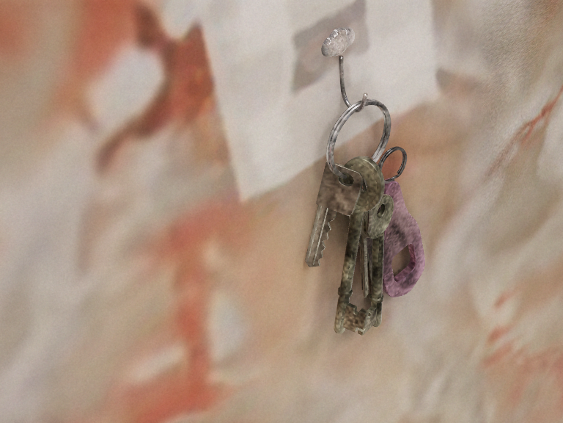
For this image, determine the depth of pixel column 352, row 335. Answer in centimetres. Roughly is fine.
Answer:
47 cm
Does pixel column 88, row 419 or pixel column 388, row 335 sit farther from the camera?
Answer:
pixel column 388, row 335
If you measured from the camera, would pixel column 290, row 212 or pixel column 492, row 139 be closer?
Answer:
pixel column 290, row 212
